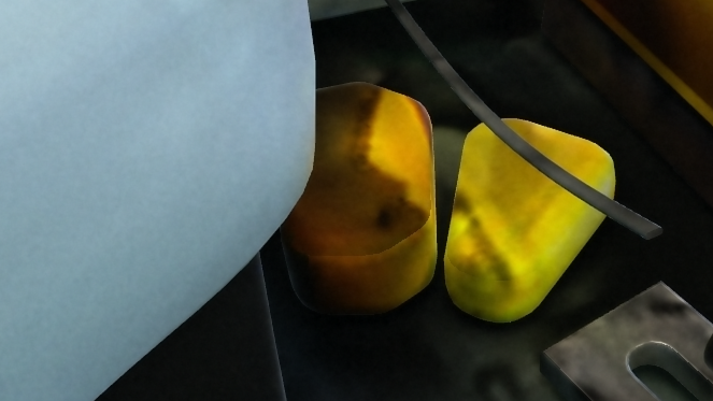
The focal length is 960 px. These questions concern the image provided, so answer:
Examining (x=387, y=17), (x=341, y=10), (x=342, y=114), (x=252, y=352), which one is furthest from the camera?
(x=387, y=17)

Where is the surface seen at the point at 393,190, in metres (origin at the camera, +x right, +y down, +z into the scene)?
(0.006, -0.002, 0.159)

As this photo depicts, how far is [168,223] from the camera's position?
7.9 centimetres

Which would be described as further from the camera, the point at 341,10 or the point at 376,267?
the point at 341,10

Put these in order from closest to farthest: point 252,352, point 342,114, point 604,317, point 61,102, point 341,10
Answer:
point 61,102
point 252,352
point 604,317
point 342,114
point 341,10

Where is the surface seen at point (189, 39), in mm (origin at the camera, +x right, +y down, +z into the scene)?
(-13, -12, 73)

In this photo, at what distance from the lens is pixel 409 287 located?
0.161 metres

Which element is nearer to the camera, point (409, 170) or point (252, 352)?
point (252, 352)

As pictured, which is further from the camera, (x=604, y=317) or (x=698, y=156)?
(x=698, y=156)

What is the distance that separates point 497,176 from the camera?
0.168m

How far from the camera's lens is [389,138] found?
0.169 metres

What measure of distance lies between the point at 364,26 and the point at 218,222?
0.492 ft

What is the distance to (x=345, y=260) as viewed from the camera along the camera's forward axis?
153 mm

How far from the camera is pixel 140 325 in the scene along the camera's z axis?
0.084 metres

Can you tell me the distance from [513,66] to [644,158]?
0.126 ft

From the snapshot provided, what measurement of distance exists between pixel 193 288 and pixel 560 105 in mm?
131

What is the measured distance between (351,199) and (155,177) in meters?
0.084

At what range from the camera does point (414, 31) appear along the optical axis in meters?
0.173

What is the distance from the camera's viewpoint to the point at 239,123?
0.081 m

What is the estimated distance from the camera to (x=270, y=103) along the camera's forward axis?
0.277ft

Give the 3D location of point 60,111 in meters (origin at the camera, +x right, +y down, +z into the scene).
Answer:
(-0.021, -0.006, 0.067)

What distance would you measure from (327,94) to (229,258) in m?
0.092

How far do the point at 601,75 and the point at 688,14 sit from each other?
3.3 centimetres
